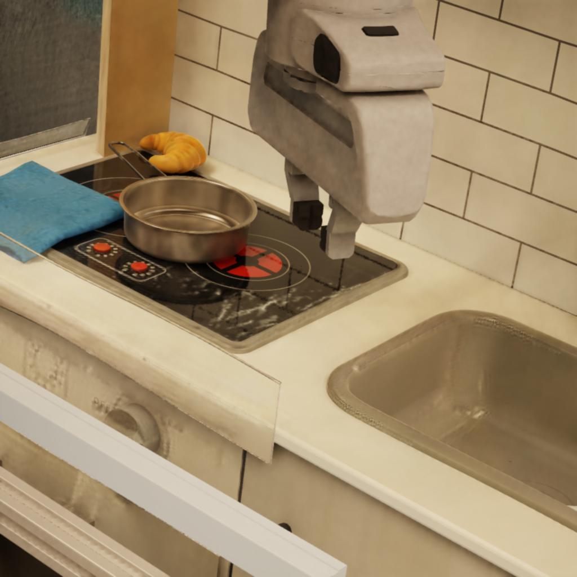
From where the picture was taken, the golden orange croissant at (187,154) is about 1.187 m away.
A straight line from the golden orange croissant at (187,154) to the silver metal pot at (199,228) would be 0.103 m long.
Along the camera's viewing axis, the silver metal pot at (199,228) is 1.106 m out.
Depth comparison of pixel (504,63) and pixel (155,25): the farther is pixel (155,25).
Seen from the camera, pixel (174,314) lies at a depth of 0.985 m.
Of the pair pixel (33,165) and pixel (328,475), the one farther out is pixel (33,165).
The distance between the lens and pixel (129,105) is 1.218 m.
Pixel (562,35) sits 1.004 m from the camera.
